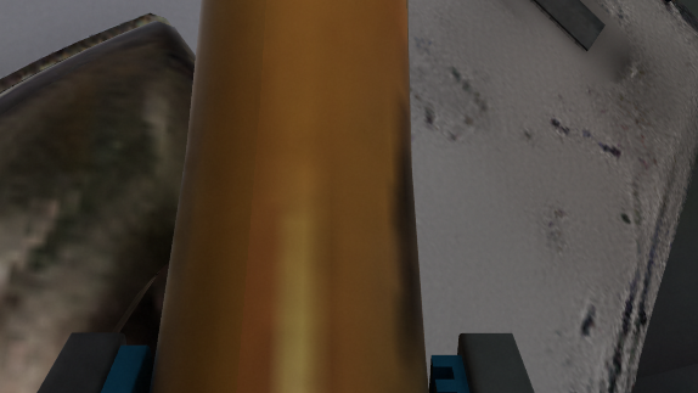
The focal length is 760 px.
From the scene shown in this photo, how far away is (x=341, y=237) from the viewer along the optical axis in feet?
0.243

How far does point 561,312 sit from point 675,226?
0.115 m

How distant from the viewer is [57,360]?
0.258 feet

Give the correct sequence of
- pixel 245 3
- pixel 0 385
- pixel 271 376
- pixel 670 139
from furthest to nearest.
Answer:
pixel 670 139 → pixel 0 385 → pixel 245 3 → pixel 271 376

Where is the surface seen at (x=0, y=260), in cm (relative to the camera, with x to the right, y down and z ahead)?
(-5.9, 1.1, 12.8)

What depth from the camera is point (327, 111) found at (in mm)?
82

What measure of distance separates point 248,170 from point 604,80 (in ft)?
1.142

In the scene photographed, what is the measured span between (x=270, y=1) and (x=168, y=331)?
0.040m

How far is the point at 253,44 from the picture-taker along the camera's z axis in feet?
0.286

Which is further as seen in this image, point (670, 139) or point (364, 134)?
point (670, 139)

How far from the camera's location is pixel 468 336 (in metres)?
0.083

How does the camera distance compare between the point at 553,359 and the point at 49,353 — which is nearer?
the point at 49,353

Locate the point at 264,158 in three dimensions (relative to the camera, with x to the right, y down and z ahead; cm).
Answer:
(-0.9, -0.4, 7.8)

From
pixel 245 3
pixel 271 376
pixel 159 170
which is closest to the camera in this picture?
pixel 271 376

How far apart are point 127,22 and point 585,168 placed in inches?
9.11

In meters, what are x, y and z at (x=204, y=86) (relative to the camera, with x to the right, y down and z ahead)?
(-0.017, -0.013, 0.090)

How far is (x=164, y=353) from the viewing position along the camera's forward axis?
0.240ft

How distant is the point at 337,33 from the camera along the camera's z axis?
0.088 meters

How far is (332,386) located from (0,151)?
10.2 cm

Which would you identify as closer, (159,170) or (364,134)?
(364,134)

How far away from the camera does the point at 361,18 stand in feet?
0.299

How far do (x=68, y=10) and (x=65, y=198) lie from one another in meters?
0.130

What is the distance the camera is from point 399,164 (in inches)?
3.36
